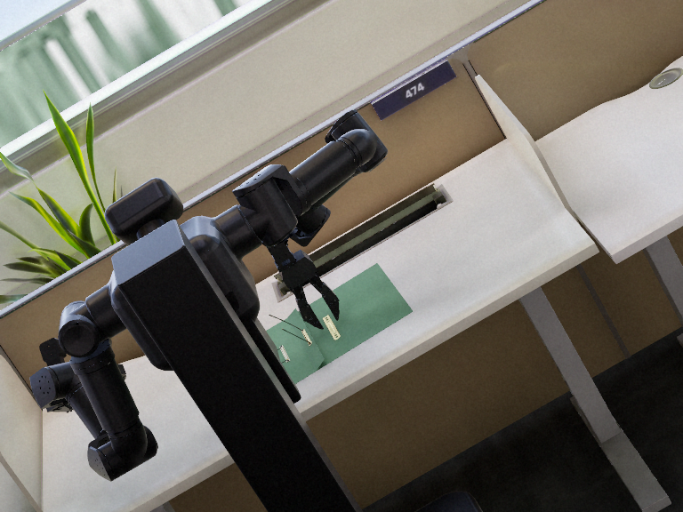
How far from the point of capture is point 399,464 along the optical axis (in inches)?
196.81

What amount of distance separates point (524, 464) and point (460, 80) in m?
1.027

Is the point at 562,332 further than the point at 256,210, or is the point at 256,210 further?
the point at 562,332

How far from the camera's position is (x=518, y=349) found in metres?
4.933

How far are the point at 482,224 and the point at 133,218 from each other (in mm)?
939

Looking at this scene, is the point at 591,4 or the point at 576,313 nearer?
the point at 591,4

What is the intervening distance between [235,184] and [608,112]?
96.5 cm

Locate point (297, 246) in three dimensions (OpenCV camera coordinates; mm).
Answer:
(-114, -24, 4730)

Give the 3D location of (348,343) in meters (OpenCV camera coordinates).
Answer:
(0.015, 0.199, 4.135)

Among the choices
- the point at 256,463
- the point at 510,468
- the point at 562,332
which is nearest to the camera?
the point at 256,463

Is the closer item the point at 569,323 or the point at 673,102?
the point at 673,102

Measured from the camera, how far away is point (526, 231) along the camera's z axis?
163.74 inches

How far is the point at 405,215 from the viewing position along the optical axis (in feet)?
15.225

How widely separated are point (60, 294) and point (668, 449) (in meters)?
1.585

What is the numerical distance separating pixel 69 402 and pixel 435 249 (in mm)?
940

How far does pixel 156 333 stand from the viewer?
3.483 metres

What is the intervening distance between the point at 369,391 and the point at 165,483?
101.7cm

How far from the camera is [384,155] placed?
3.939 meters

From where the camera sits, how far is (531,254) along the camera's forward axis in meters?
4.046

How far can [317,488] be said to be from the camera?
11.993 feet

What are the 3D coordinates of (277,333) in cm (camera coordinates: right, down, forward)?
(-15.3, 18.7, 437.4)

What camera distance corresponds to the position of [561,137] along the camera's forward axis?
462.8cm

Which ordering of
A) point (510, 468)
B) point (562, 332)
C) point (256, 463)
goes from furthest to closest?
point (510, 468)
point (562, 332)
point (256, 463)
